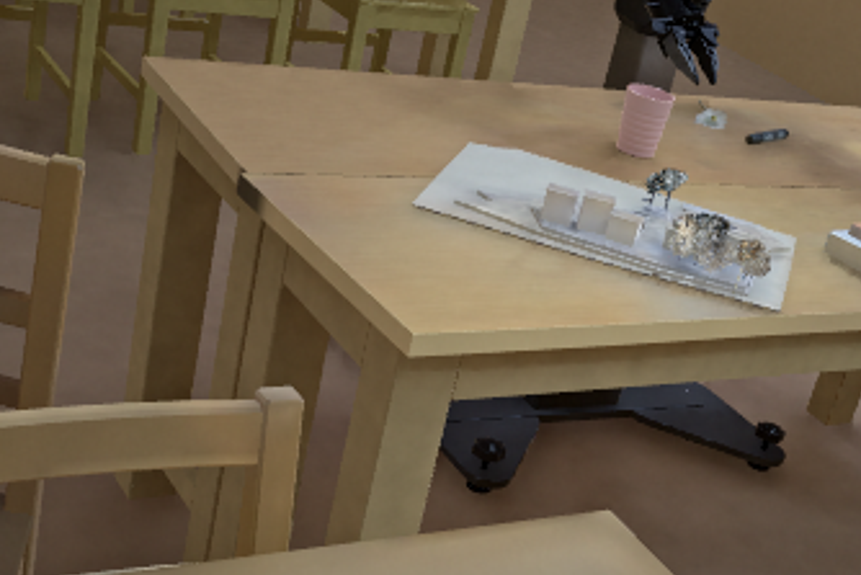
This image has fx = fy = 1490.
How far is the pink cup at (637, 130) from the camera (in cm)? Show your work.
Real span: about 12.6 cm
Endpoints: (629, 157), (652, 87)
Span in the image = sqrt((652 - 629)^2 + (157 - 87)^2) = 74 px
Depth = focal length * real span / span in the image = 1490 * 12.6 / 74 = 253.7 cm
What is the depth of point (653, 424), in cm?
320.3
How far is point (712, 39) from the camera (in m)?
2.326
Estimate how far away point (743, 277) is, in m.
2.005
